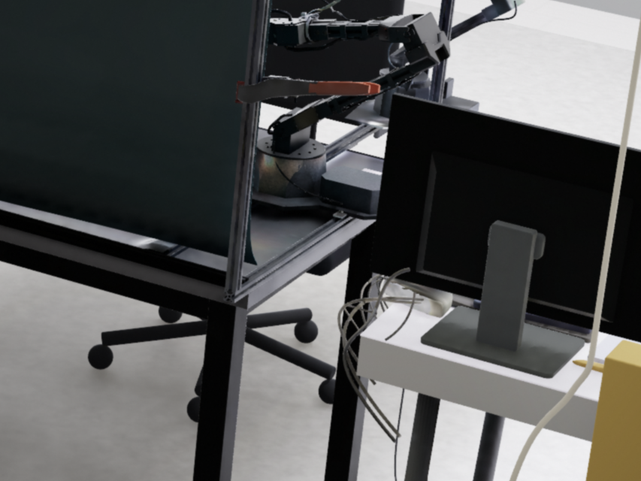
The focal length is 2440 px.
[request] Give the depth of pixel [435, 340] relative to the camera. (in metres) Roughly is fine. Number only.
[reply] 3.9
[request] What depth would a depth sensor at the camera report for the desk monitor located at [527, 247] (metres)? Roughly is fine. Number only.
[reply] 3.8
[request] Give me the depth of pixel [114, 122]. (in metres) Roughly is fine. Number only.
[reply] 4.0
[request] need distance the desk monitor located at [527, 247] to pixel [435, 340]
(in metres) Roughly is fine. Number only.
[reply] 0.2
